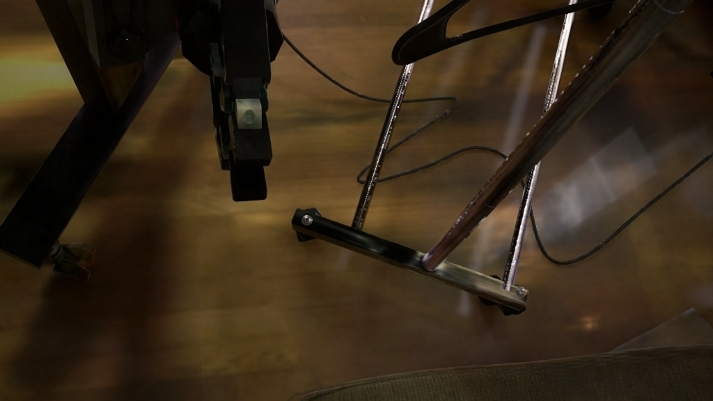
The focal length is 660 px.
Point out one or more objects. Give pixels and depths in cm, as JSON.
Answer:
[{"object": "black clothes hanger", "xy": [418, 44], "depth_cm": 49.1}, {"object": "metal clothes rack", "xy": [562, 119], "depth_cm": 55.9}]

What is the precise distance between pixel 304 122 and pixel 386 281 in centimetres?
32.2

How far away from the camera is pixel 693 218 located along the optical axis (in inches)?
48.91

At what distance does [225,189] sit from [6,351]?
41.2 centimetres

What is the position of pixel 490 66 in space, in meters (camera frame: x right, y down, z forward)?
(0.262, -0.262, 1.295)

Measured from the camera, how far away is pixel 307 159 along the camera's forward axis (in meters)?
1.17

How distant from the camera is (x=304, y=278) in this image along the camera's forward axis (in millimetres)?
1095

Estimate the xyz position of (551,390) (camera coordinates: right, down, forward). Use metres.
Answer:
(0.181, 0.175, 0.613)

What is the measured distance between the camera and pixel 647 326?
1.15 meters

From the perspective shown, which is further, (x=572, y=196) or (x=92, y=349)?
(x=572, y=196)

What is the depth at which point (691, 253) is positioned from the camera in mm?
1216

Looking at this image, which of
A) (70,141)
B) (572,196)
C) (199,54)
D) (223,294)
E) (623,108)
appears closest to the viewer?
(199,54)

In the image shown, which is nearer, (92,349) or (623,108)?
(92,349)

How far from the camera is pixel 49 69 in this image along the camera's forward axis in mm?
1162

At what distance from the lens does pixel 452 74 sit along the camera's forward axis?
4.185 feet

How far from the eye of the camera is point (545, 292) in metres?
1.15

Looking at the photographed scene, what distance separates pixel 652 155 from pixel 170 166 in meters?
0.90

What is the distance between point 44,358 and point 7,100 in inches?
17.68
